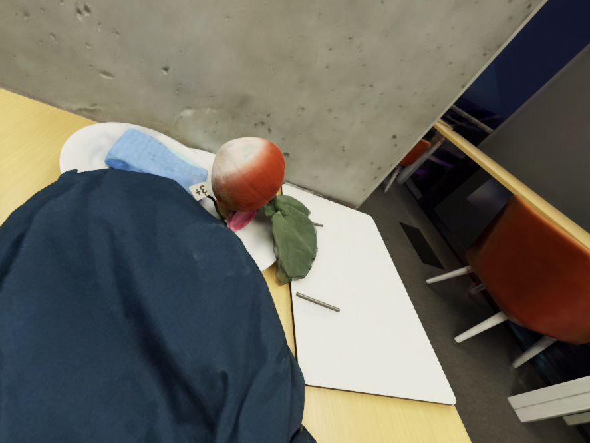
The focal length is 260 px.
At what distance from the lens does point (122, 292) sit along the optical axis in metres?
0.164

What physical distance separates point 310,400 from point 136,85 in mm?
413

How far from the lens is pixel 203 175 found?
0.340m

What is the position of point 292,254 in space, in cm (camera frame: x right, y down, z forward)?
(-1.0, 3.6, 32.0)

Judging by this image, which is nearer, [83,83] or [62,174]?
[62,174]

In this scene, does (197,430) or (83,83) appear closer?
(197,430)

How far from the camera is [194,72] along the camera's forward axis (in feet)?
1.013

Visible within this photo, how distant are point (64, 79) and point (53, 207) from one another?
0.265m

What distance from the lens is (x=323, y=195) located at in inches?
19.50

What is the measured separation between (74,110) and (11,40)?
0.093 m

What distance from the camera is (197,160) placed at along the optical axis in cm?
35.3

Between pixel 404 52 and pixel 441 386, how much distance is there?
0.404m

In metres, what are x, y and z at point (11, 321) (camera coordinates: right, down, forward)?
(-0.136, 0.046, 0.111)

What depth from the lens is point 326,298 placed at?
1.090 feet

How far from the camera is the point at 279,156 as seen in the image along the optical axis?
273 millimetres

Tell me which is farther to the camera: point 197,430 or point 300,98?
point 300,98

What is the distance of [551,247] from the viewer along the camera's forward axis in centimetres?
129.8
